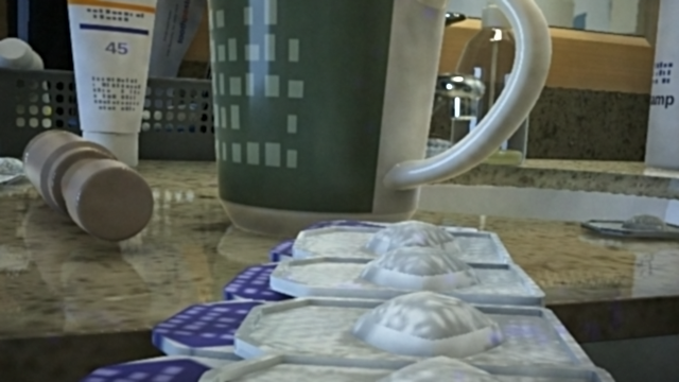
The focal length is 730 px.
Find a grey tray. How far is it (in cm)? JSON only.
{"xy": [169, 149], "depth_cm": 52.9}
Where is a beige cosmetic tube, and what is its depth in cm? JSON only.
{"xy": [64, 168], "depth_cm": 23.2}
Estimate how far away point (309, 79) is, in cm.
22.4
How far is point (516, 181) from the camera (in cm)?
67.9
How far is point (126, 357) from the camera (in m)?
0.135
